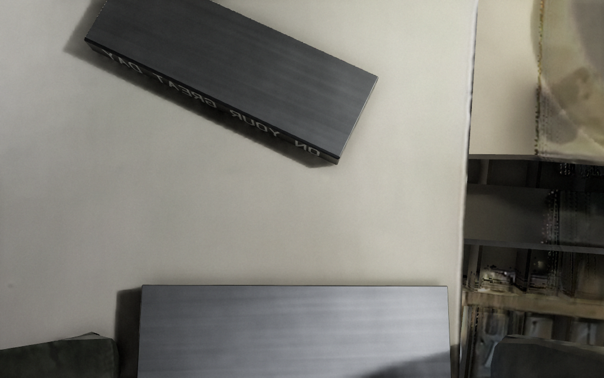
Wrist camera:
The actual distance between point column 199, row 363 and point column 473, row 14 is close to 11.1 cm.
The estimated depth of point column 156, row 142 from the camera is 13.8 cm.
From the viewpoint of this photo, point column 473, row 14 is 14.5 cm away.
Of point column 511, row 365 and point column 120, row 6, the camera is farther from point column 120, row 6.
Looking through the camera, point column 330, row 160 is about 13.5 cm away.
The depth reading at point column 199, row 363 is 12.3 cm.
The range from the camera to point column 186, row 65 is 13.5 cm.
